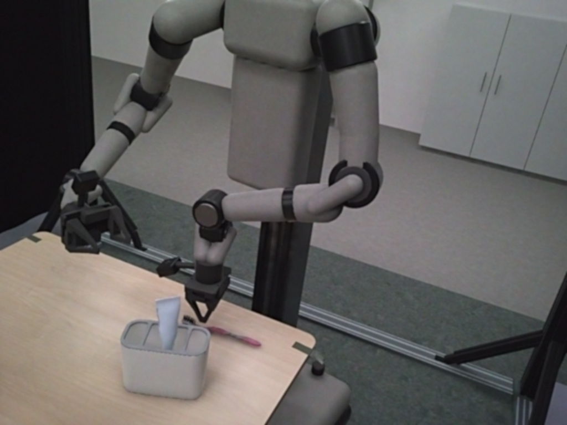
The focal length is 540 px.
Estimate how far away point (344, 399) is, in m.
1.562
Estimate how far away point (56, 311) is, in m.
1.146
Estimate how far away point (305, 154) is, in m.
1.132
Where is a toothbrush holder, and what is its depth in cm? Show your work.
Pixel: (189, 359)
Edge pixels: (121, 354), (206, 364)
Size in the image = √((206 − 121)² + (364 − 354)²) = 86 px
True size ≈ 14.9 cm
Depth = focal length × true size / size in the image = 540 × 14.9 / 86 = 93.6 cm
